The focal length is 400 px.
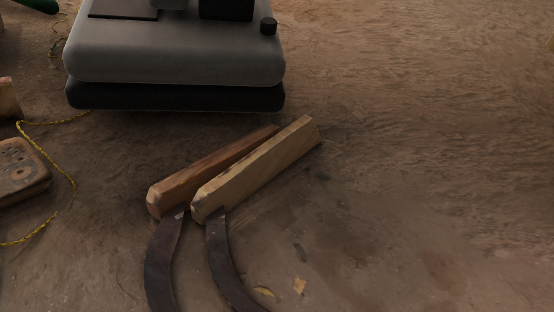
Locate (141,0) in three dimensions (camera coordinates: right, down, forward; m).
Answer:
(-0.324, -0.370, 0.956)

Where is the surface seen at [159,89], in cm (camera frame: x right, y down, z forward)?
(-26.0, -14.7, 88.7)

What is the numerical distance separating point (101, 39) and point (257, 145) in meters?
0.391

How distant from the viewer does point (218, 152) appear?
2.669 ft

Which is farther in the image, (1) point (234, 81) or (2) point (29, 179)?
(1) point (234, 81)

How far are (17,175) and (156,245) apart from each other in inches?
11.85

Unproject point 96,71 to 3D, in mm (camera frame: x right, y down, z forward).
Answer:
(-372, -174, 827)

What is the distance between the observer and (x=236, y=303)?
672 millimetres

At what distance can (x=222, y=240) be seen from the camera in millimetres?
742

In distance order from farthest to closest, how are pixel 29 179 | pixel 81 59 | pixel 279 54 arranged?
pixel 279 54, pixel 81 59, pixel 29 179

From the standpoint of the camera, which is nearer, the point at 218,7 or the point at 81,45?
the point at 81,45

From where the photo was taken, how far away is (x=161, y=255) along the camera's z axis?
2.312 ft

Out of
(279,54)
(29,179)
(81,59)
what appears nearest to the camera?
(29,179)

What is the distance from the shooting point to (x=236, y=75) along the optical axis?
883 mm

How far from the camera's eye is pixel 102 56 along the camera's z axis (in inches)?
32.15

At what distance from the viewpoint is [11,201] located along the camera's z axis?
0.743m

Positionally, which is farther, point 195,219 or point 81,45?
point 81,45

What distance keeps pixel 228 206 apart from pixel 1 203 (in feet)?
1.335

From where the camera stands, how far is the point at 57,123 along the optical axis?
91.1cm

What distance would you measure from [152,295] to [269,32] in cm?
60.9

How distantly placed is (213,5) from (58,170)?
0.489 m

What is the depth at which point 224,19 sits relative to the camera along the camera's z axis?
95.2 cm

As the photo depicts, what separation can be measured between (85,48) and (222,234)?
0.465 m
